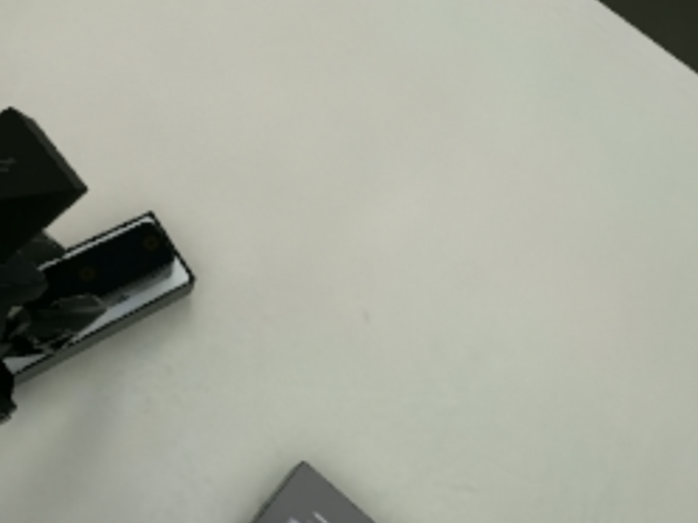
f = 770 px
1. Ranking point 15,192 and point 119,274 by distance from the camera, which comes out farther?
point 119,274
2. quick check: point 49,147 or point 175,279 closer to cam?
point 49,147
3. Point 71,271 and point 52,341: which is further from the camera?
point 71,271
